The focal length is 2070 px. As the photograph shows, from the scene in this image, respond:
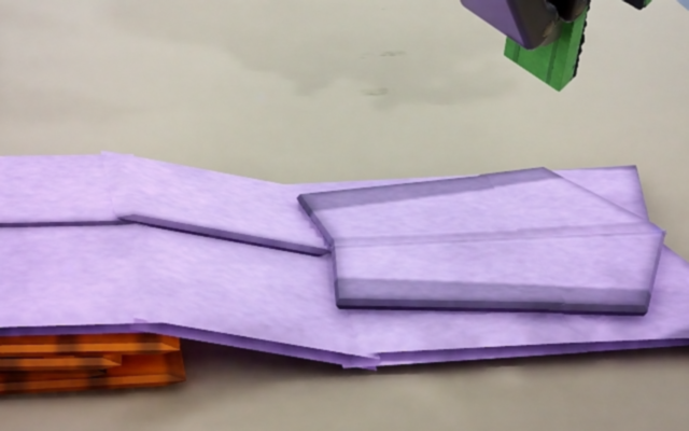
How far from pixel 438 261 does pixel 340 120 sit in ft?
0.62

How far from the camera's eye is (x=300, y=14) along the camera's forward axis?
105.7 centimetres

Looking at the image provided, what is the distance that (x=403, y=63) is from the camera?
3.237 ft

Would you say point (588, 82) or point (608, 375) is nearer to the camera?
point (608, 375)

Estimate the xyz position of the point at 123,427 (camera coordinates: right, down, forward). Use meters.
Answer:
(-0.069, 0.066, 0.645)

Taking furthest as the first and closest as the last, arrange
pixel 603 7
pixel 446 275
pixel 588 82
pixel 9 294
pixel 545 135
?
pixel 603 7
pixel 588 82
pixel 545 135
pixel 446 275
pixel 9 294

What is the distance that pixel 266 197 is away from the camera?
78.8 cm

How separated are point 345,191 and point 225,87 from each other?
0.561 ft

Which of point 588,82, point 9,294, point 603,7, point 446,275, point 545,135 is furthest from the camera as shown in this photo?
point 603,7

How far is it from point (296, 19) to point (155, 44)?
0.08 metres

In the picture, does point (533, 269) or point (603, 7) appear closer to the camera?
point (533, 269)

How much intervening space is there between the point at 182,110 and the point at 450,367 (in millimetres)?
272

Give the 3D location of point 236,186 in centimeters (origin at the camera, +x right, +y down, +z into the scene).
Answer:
(-4.1, -1.1, 79.1)

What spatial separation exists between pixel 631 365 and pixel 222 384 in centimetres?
13.7

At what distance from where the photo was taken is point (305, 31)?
40.53 inches

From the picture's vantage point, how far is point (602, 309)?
0.70 metres

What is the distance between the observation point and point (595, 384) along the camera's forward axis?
67.8cm

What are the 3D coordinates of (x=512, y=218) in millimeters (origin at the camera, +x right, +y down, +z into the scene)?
(63, 1, 773)

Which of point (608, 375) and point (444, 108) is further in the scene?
point (444, 108)

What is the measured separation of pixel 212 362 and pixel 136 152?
0.658 ft

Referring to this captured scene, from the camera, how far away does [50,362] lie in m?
0.66

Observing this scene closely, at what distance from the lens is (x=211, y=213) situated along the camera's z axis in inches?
29.63

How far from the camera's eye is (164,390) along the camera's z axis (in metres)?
0.67
